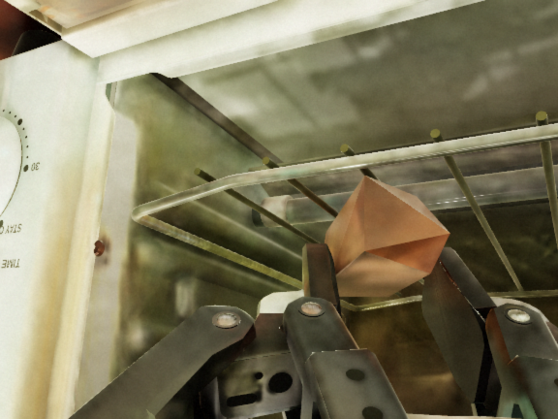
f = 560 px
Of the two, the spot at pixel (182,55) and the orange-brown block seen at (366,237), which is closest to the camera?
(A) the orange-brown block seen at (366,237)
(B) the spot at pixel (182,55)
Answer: (A) the orange-brown block seen at (366,237)
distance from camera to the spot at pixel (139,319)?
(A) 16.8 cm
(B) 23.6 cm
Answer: (A) 16.8 cm
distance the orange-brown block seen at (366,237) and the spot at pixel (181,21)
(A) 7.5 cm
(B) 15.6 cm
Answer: (A) 7.5 cm
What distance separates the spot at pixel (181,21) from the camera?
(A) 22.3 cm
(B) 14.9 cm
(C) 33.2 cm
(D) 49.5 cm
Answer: (B) 14.9 cm
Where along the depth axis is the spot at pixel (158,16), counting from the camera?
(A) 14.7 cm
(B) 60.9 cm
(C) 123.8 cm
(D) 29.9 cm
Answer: (A) 14.7 cm
